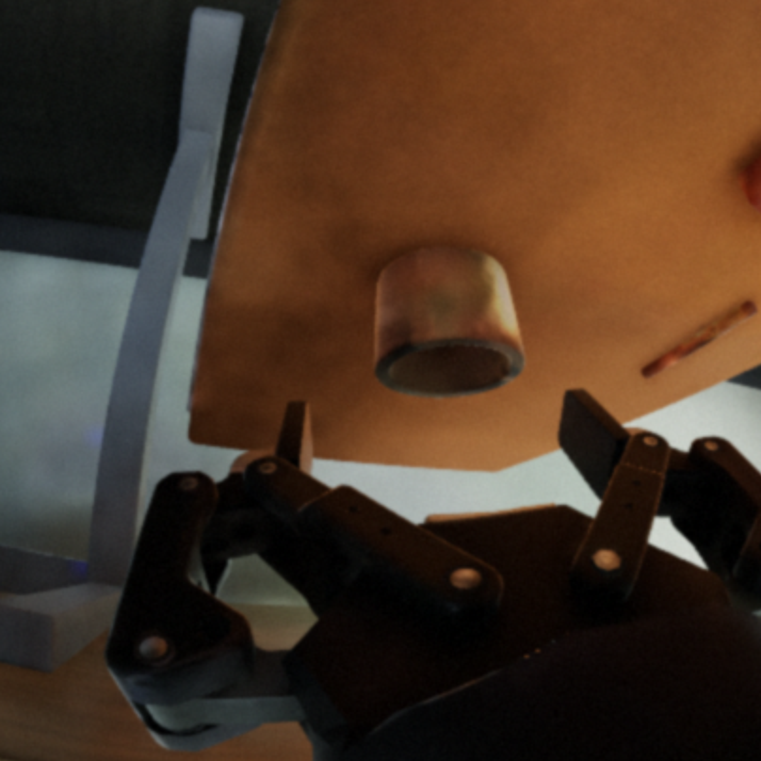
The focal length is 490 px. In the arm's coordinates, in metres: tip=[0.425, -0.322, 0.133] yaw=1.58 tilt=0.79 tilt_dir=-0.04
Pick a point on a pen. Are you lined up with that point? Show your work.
Pen: pixel (748, 311)
Spot straight below the gripper: (429, 309)
Error right in the image ≈ 0.193 m
Error up in the image ≈ -0.021 m
Image right, in the arm's axes = (cos(yaw), sin(yaw)) = (cos(1.58), sin(1.58)) = (-0.009, 1.000)
Image up, in the arm's axes = (-sin(yaw), cos(yaw)) = (-1.000, -0.009)
Move = error right × image right + error up × image up = 0.193 × (-0.009, 1.000) + (-0.021) × (-1.000, -0.009) = (0.019, 0.193) m
Target = tip + move = (0.425, -0.322) + (0.019, 0.193) = (0.444, -0.129) m
Length of the move = √(0.019² + 0.193²) = 0.194 m
Lined up (within 0.02 m)? 0.194 ≥ 0.02, so no
